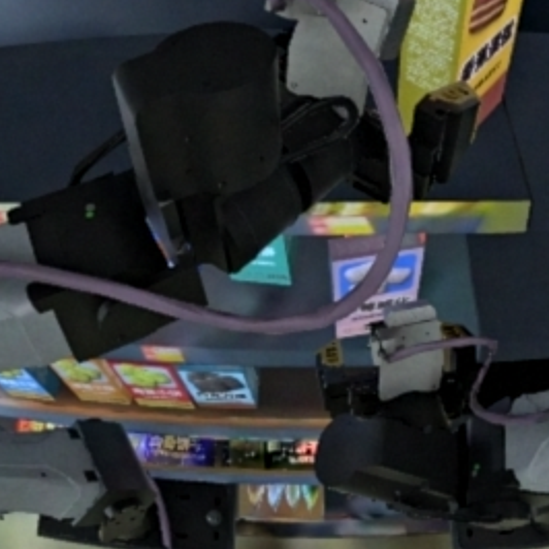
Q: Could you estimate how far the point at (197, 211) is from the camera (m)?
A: 0.290
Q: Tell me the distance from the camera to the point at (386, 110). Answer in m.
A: 0.192
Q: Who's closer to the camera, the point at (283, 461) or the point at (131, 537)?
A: point at (131, 537)
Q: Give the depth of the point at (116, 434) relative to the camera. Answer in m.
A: 0.483
